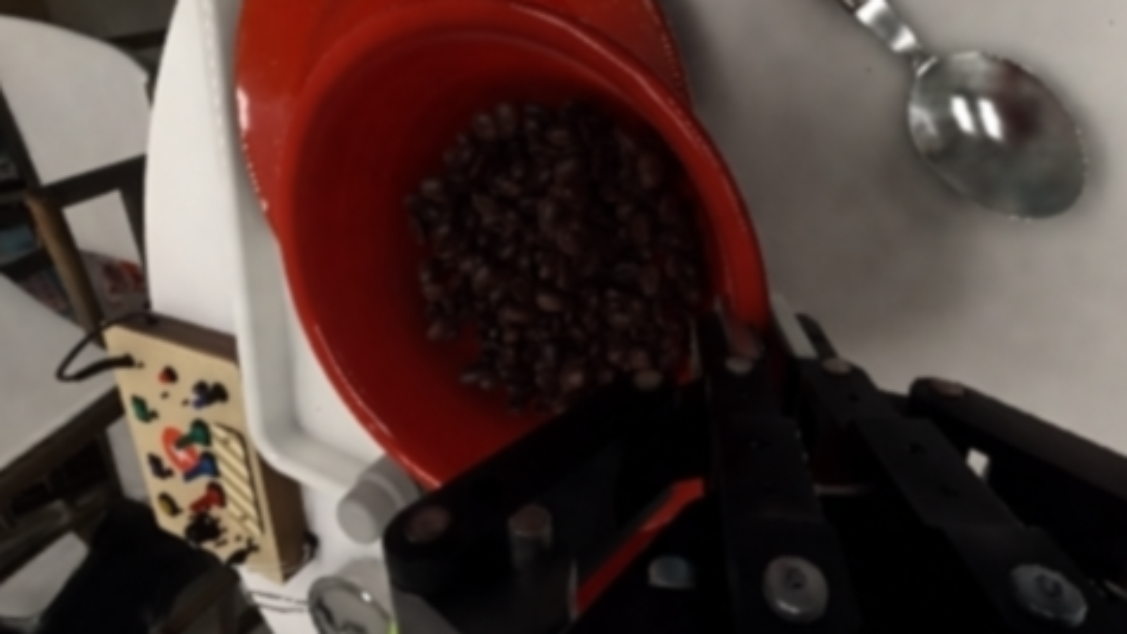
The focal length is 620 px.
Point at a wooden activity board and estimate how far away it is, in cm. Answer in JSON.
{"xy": [202, 397], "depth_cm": 41.3}
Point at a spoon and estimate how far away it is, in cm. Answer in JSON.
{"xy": [959, 124], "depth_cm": 21.8}
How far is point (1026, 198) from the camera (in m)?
0.20
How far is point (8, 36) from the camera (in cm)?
95.7
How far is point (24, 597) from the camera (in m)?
1.24
